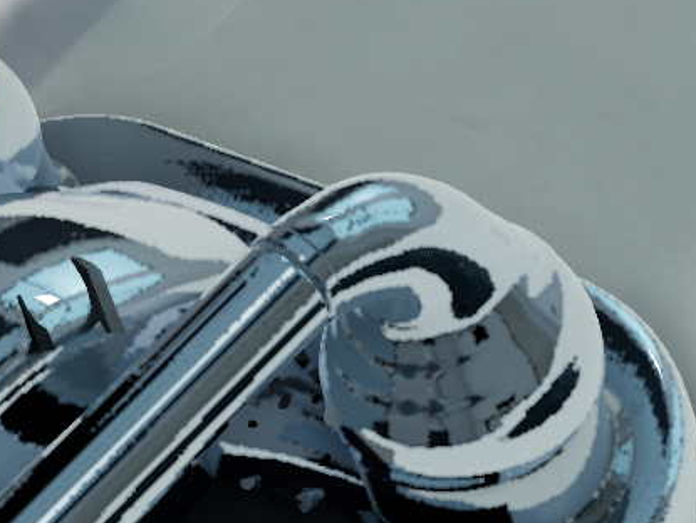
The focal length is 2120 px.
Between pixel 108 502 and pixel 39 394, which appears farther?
pixel 39 394

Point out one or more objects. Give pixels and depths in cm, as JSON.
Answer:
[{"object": "chrome faucet", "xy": [319, 522], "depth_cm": 26.0}]

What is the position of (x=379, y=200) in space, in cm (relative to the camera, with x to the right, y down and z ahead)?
(0.3, -0.6, 22.1)

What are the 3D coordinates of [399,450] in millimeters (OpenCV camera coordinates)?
(6, 21, 237)

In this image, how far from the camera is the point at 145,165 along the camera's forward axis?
0.317 meters

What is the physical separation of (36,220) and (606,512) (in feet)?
0.251

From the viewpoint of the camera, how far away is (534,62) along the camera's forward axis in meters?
0.331

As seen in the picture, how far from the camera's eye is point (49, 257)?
247 millimetres

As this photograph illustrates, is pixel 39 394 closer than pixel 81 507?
No

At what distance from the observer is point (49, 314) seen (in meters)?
0.240

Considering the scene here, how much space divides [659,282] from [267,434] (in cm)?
6.4

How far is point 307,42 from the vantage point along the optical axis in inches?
13.77

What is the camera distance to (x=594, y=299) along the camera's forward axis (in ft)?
0.903

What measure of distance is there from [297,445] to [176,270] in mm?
26

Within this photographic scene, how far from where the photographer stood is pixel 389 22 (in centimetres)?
34.8

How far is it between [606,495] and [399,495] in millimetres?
25

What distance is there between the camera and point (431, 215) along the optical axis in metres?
0.224
